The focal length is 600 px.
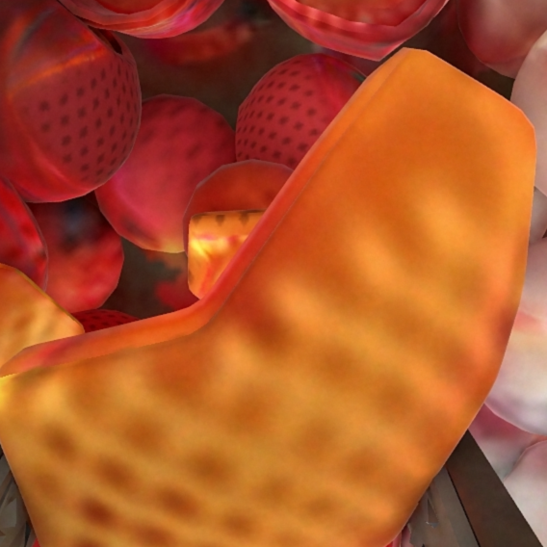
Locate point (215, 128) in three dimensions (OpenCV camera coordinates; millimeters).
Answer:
(-25, -61, 253)

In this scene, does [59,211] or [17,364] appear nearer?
[17,364]

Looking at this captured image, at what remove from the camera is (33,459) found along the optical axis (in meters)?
0.067

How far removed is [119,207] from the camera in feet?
0.829

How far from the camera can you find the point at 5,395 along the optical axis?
64 millimetres

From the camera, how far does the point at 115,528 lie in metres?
0.070

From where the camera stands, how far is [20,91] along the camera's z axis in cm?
19.0

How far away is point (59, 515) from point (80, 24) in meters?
0.178

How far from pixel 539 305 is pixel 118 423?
0.206 m

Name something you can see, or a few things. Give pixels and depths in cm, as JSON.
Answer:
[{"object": "orange foam net", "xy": [168, 427], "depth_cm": 6.1}]

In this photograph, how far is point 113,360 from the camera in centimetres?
6.2

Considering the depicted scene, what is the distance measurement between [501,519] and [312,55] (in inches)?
8.14

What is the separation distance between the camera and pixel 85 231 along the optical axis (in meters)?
0.260

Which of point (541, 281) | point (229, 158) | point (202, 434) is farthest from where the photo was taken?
point (229, 158)

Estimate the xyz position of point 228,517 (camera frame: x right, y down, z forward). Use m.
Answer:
(-0.005, 0.027, 0.066)

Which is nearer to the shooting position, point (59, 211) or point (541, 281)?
point (541, 281)

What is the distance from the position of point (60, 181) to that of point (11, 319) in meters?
0.067

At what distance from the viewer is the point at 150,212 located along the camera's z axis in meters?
0.248
